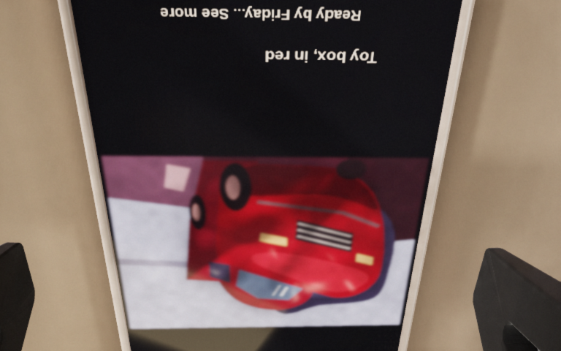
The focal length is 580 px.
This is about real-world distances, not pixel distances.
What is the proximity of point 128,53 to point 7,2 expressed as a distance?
0.03 metres

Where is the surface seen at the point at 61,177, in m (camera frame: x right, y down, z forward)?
(-0.054, 0.000, 0.143)

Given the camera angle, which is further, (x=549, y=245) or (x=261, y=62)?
(x=549, y=245)

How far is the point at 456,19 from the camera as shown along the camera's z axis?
4.46 inches

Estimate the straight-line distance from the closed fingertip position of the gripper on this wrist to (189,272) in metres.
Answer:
0.04

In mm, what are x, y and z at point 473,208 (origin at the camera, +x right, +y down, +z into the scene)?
(50, 8, 151)

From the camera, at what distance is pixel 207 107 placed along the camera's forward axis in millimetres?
122

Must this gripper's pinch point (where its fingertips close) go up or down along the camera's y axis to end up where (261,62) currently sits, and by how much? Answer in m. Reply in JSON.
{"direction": "up", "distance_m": 0.041}

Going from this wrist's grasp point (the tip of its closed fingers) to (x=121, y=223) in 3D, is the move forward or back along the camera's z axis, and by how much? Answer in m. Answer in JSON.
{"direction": "forward", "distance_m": 0.022}

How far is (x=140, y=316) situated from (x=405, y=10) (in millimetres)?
101

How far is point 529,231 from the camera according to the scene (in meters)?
0.15

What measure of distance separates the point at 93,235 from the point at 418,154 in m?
0.09

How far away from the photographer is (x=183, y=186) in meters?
0.13

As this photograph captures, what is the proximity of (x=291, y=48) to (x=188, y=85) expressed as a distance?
22 mm

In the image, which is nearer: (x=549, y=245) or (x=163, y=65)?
(x=163, y=65)

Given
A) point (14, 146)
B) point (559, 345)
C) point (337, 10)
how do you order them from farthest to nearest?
point (14, 146) > point (337, 10) > point (559, 345)

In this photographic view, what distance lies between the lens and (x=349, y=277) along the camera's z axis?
148 mm

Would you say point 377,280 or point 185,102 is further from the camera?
point 377,280

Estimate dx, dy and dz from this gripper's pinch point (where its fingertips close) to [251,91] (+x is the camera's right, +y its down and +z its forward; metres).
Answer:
(-0.001, -0.036, 0.004)

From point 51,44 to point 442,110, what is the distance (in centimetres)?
8.4

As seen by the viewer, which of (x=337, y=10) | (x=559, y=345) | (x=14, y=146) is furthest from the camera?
(x=14, y=146)

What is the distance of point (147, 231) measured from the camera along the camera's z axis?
139 mm

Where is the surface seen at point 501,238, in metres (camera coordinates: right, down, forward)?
(0.059, 0.017, 0.156)

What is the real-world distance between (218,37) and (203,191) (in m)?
0.04

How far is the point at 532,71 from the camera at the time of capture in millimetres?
131

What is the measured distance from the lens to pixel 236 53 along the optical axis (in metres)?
0.12

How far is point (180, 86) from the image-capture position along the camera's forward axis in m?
0.12
